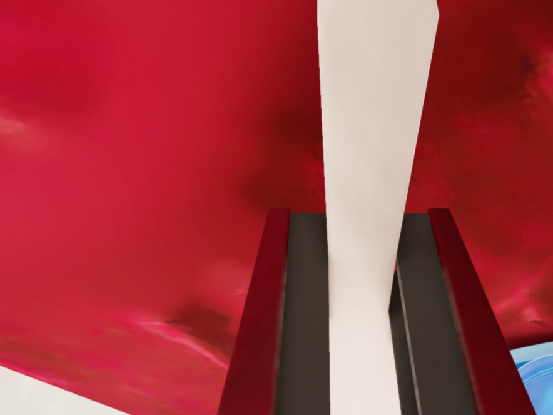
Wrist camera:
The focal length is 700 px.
Measured from the camera, the closer of the spot at pixel <337, 308> and the spot at pixel <244, 332> is the spot at pixel <244, 332>.
Measured from the camera, the closer of the spot at pixel <430, 5> and the spot at pixel <264, 330> is the spot at pixel <430, 5>.
Along the camera's viewing axis, the spot at pixel <478, 341> is 106 mm out.
